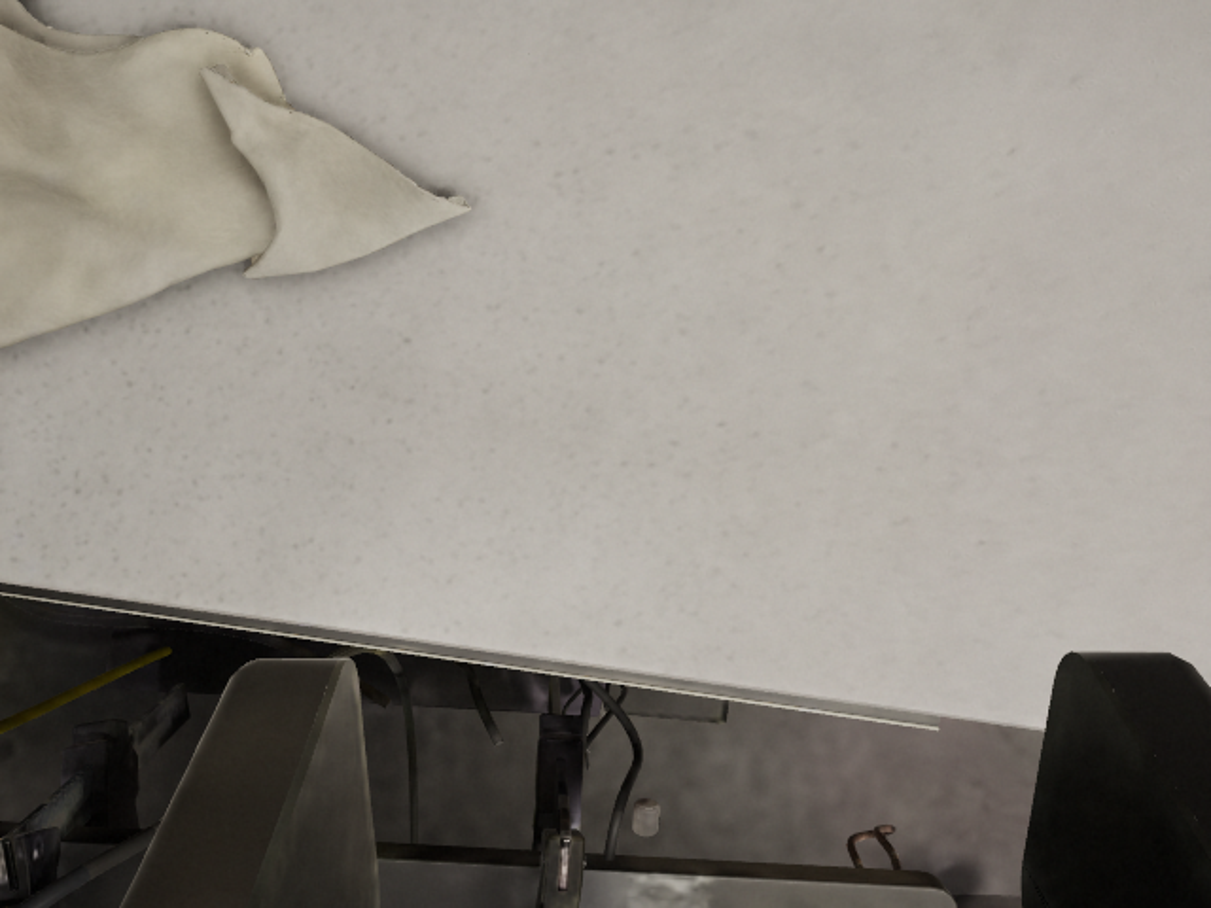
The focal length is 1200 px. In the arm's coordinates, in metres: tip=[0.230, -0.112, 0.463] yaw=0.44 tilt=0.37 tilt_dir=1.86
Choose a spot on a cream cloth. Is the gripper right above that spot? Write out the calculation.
Cream cloth: at (89, 129)
Where the gripper would land: (566, 450)
Error right in the picture ≈ -0.164 m
Error up in the picture ≈ 0.114 m
Picture right, in the arm's axes = (cos(yaw), sin(yaw)) = (cos(0.44), sin(0.44)) = (0.905, 0.426)
Picture up, in the arm's axes = (-sin(yaw), cos(yaw)) = (-0.426, 0.905)
Move = error right * picture right + error up * picture up = -0.164 * (0.905, 0.426) + 0.114 * (-0.426, 0.905) = (-0.197, 0.033) m
New position = tip + move = (0.230, -0.112) + (-0.197, 0.033) = (0.033, -0.079) m
Length of the move = sqrt((-0.197)^2 + 0.033^2) = 0.200 m
Lined up (within 0.02 m)? 0.200 >= 0.02, so no
